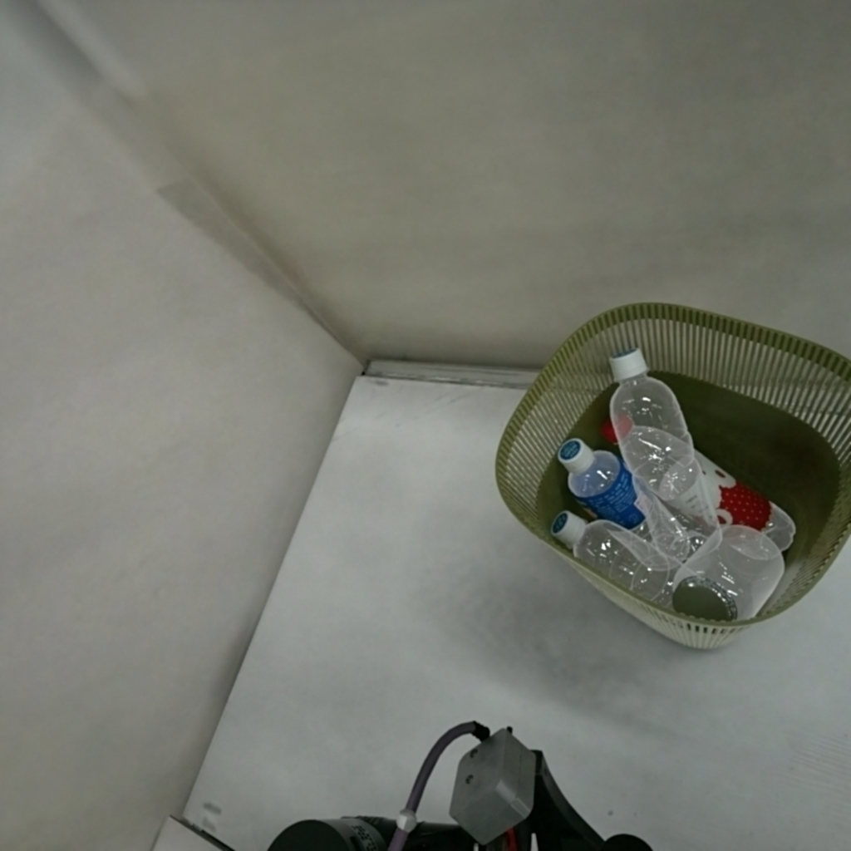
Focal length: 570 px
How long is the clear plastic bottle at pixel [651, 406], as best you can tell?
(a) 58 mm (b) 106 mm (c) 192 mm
c

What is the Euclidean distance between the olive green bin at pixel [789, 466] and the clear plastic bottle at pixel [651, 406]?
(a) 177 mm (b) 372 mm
a

